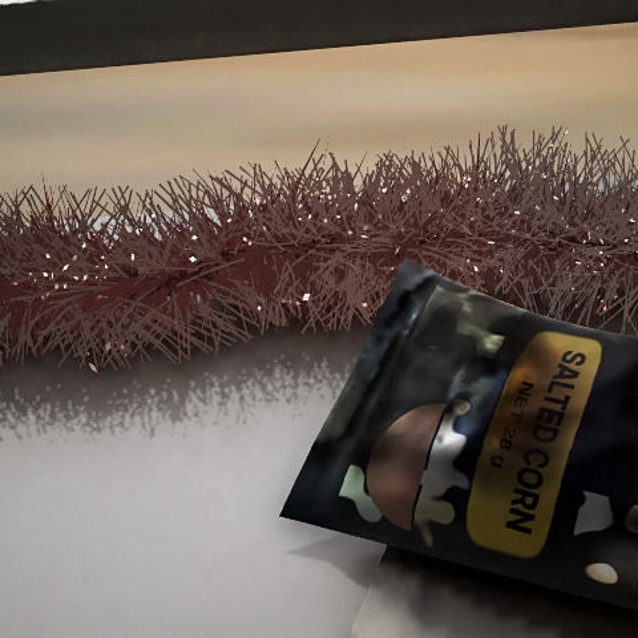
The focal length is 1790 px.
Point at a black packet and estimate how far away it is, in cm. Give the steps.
Location: (488, 416)
Edge pixels: (490, 571), (556, 319)
Size in the image = sqrt((556 - 490)^2 + (571 - 319)^2) = 260 px
Actual size ≈ 10.3 cm
Depth = focal length * actual size / size in the image = 1790 * 10.3 / 260 = 70.9 cm
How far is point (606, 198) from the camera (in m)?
0.79
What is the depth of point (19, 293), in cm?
82.5
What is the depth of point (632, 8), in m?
0.97
